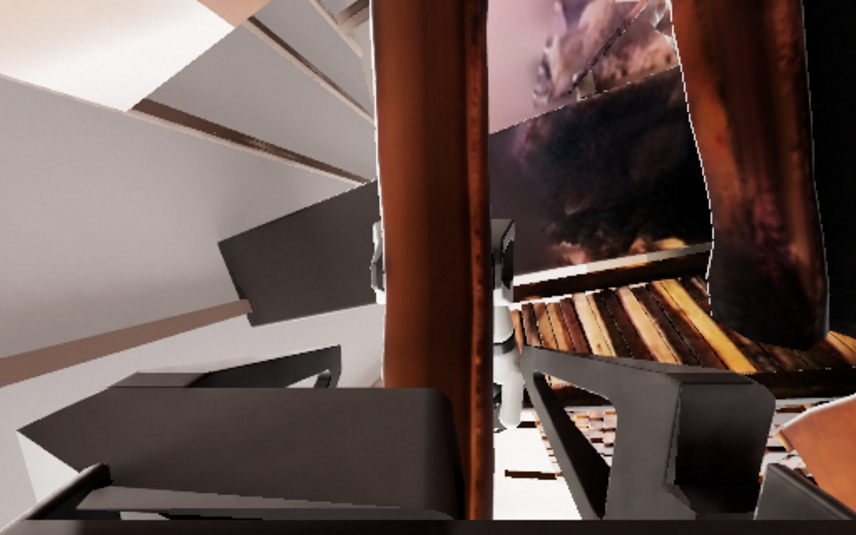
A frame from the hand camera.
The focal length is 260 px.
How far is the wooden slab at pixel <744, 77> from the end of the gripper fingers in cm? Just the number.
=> 27.6
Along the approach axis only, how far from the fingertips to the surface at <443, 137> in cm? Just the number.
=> 2.4
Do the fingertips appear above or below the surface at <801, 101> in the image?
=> below
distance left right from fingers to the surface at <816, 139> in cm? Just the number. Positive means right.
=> 24.6
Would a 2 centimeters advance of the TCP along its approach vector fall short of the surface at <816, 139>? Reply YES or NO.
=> YES
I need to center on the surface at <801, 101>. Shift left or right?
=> right
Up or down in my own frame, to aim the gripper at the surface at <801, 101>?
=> up
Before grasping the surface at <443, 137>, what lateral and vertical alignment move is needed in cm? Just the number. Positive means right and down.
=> [0.7, -11.0]
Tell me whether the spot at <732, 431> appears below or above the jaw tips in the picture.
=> below
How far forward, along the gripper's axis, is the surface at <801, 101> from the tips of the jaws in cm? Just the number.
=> 4.8
